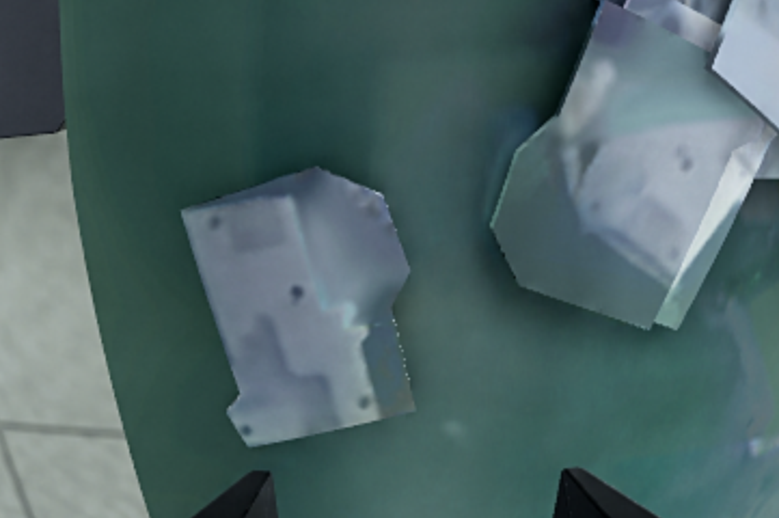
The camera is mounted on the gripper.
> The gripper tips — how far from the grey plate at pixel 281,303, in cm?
4.3 centimeters.
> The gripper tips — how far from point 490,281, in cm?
4.4 centimeters.
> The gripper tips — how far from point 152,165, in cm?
6.9 centimeters.
